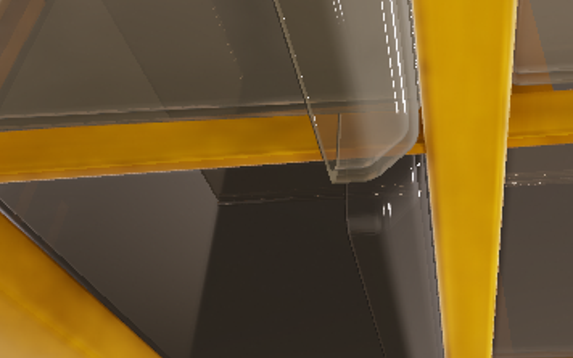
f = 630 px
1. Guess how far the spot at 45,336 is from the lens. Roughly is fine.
roughly 0.15 m
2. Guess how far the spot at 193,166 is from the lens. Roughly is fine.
roughly 0.10 m
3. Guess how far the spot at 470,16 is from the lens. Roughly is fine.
roughly 0.07 m
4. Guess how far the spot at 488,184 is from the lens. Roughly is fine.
roughly 0.10 m
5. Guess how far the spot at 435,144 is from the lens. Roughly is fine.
roughly 0.09 m
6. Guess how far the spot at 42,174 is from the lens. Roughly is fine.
roughly 0.11 m
